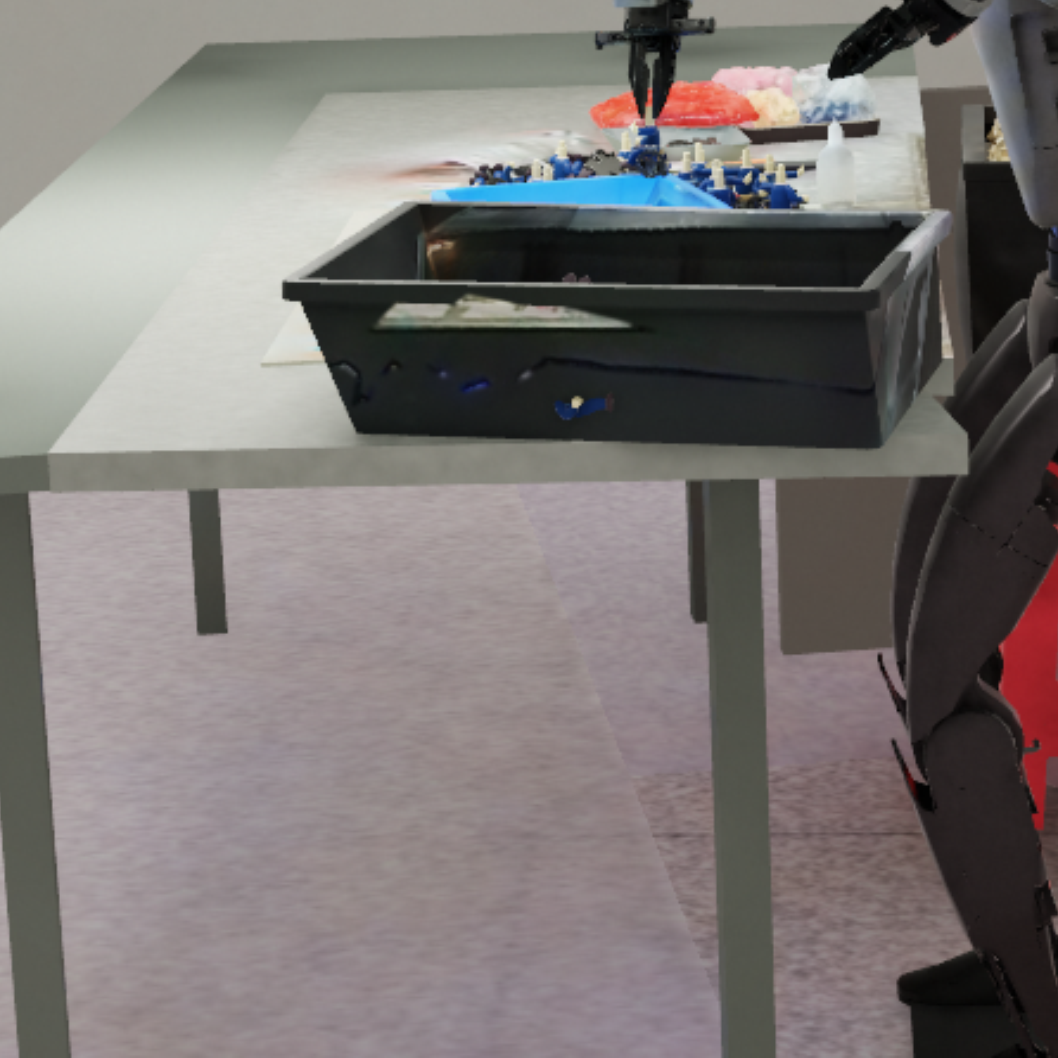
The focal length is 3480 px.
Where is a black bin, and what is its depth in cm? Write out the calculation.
Location: (807, 281)
Endpoints: (306, 318), (941, 330)
Size in pixels = sqrt((941 - 306)^2 + (330 - 318)^2) = 635 px
Real size: about 48.4 cm
Distance = focal length * real size / size in pixels = 3480 * 48.4 / 635 = 265.2 cm
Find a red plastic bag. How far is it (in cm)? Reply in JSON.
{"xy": [679, 105], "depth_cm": 373.0}
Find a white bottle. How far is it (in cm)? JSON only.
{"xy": [836, 176], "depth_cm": 332.3}
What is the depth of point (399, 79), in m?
4.326
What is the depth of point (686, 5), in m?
3.169
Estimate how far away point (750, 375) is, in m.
2.467
